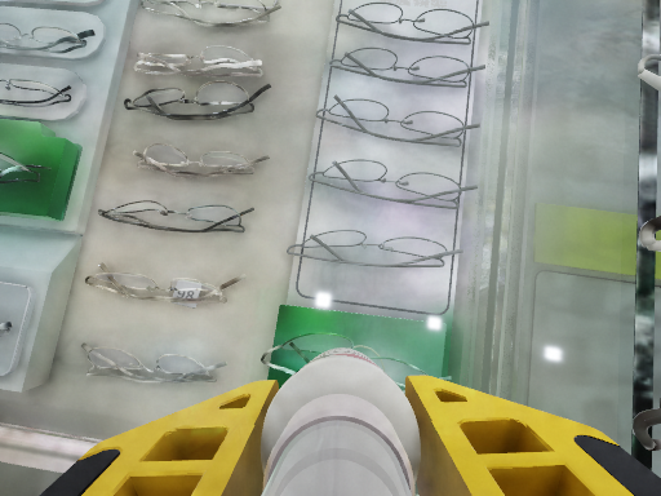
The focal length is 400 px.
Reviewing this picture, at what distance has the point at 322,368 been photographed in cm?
7.1

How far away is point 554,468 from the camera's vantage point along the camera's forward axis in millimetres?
57

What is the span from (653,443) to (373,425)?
0.128 metres

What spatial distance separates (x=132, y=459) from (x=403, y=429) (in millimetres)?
43

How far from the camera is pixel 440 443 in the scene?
0.210ft

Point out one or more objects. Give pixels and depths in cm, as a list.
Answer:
- white spray bottle (319, 384): 6.8 cm

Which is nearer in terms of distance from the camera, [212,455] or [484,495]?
[484,495]

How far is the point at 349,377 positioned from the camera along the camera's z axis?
68mm

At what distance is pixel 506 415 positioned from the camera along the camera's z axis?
70mm

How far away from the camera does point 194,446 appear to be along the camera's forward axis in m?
0.073

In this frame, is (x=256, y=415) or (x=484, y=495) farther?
(x=256, y=415)

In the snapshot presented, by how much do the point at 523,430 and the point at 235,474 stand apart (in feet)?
0.154

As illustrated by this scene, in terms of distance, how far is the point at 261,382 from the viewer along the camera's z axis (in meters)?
0.088

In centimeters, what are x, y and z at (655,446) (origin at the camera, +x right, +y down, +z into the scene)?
(10.1, 6.2, 12.6)

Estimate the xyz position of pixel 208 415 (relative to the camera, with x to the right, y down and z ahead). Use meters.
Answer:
(-0.023, 0.031, 0.075)

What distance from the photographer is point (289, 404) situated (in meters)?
0.067

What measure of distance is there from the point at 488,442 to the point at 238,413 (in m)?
0.046
